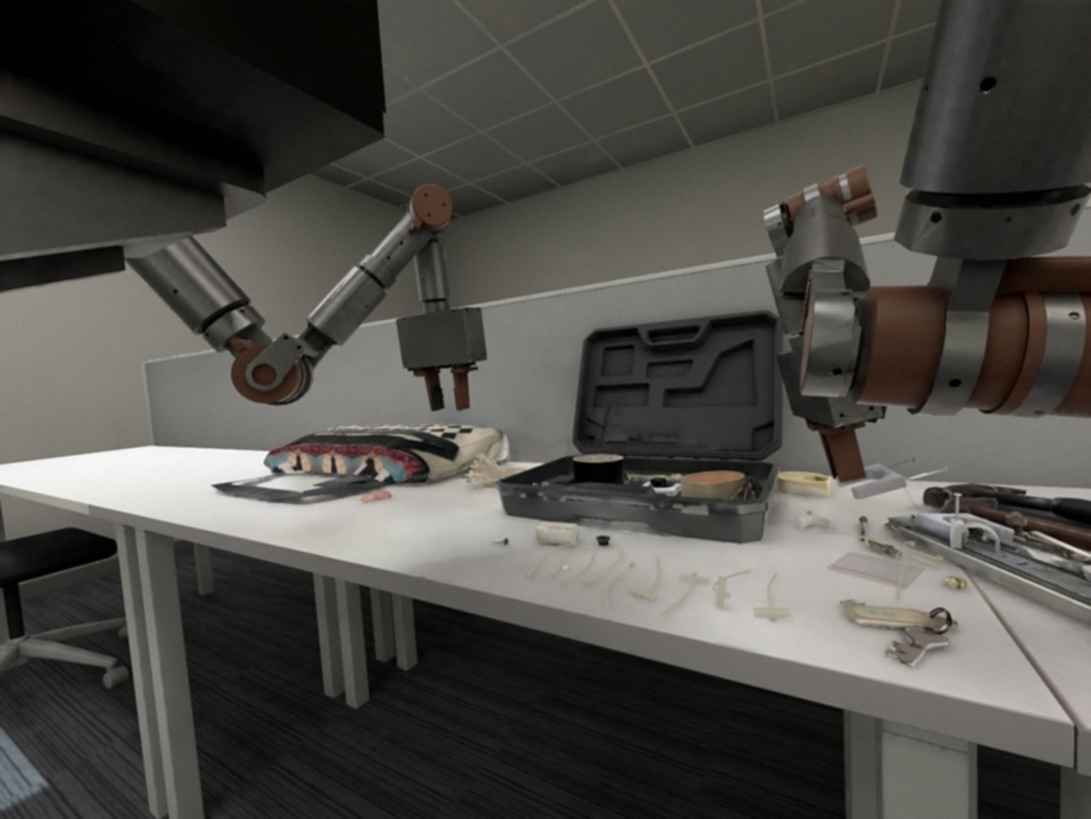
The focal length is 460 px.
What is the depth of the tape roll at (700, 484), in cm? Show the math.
Actual size ~ 8.4 cm
Edge pixels: (681, 485), (742, 485)
Size in pixels = 742 - 681 = 61 px
Distance from the camera = focal length * actual size / size in pixels = 460 * 8.4 / 61 = 63.3 cm
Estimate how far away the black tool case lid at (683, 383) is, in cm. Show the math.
Actual size ~ 37.5 cm
Edge pixels: (578, 382), (783, 385)
Size in pixels = sqrt((783 - 578)**2 + (385 - 382)**2) = 205 px
Distance from the camera = focal length * actual size / size in pixels = 460 * 37.5 / 205 = 84.1 cm
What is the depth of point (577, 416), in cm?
92.3
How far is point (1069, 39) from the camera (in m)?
0.163
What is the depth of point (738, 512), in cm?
50.0
